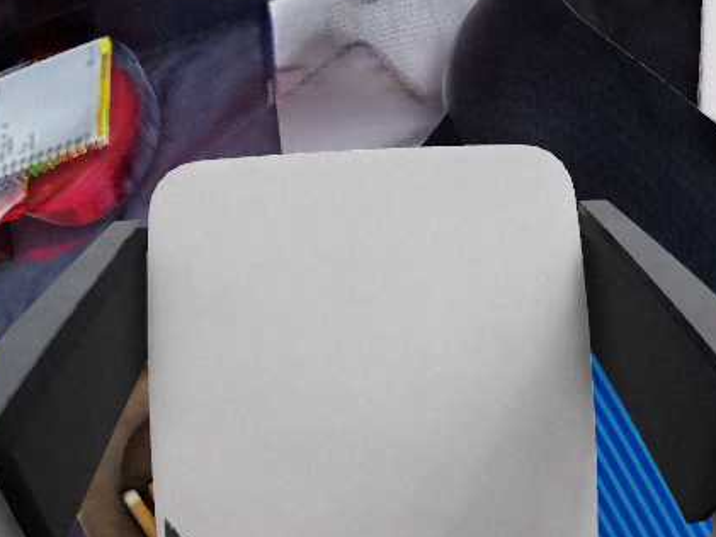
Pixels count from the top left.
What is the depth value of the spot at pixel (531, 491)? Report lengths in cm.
6.7 centimetres
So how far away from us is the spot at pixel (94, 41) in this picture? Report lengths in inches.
14.3 inches
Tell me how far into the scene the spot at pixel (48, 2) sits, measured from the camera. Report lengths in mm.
336 millimetres
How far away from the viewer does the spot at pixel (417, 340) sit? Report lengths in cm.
7.0 centimetres
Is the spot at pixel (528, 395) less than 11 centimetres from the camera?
yes
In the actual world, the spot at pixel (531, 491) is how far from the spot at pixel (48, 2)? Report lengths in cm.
39.4 centimetres
